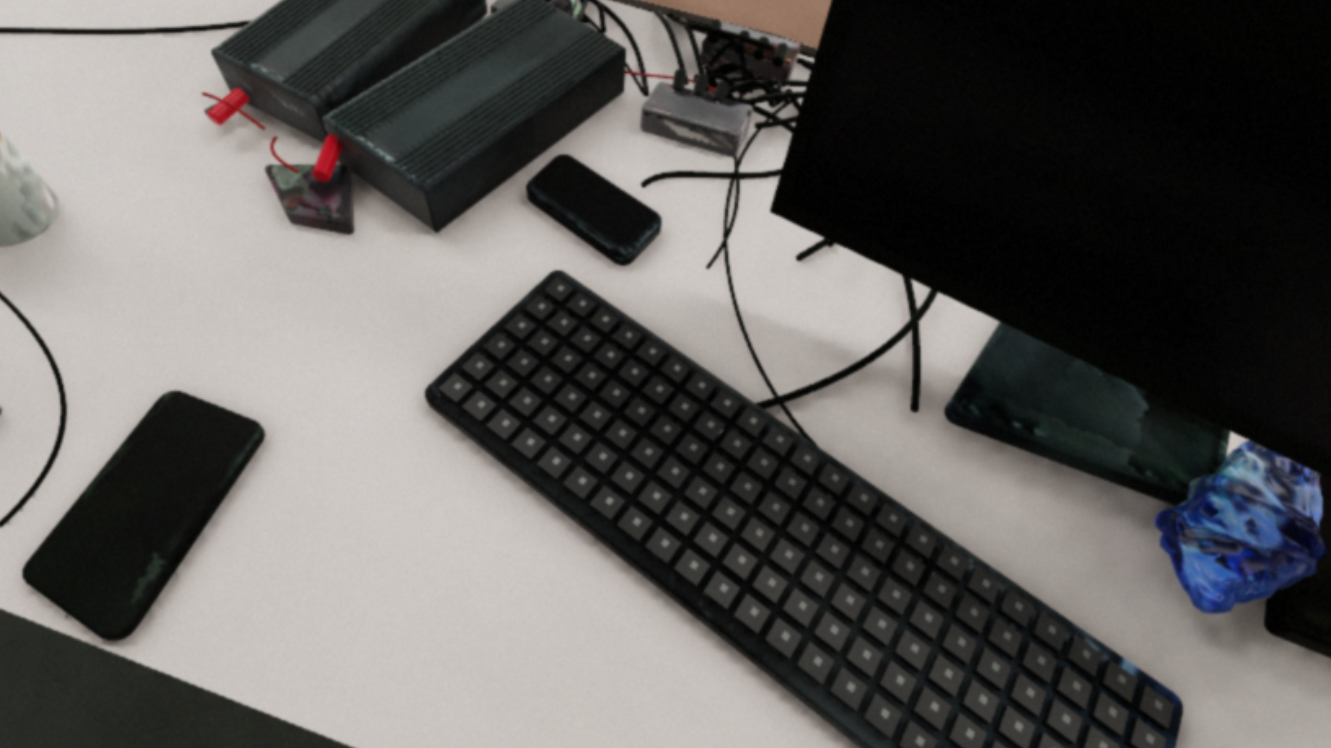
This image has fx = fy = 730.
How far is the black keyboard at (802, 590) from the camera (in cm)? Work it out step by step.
Actual size: about 13.5 cm
Edge pixels: (753, 662), (874, 487)
Size in the image = sqrt((874 - 753)^2 + (662 - 487)^2) = 213 px
Depth = focal length * actual size / size in the image = 730 * 13.5 / 213 = 46.3 cm
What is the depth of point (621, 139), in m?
0.654
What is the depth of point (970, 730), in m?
0.396
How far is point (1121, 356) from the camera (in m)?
0.428
